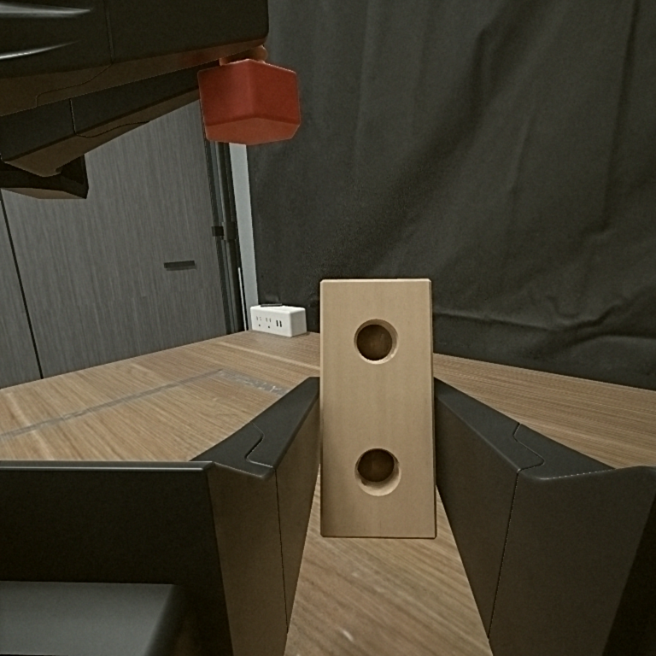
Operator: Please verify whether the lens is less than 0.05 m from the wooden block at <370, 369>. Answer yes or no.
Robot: No
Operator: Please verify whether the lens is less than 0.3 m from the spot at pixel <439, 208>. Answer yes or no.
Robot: No
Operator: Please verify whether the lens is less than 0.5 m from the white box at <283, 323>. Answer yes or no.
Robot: No
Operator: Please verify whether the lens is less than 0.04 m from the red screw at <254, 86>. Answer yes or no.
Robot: No
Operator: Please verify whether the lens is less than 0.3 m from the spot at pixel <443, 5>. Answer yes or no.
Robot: No
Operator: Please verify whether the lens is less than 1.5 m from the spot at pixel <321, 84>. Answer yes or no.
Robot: Yes
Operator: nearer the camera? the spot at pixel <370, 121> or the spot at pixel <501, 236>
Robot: The spot at pixel <501, 236>
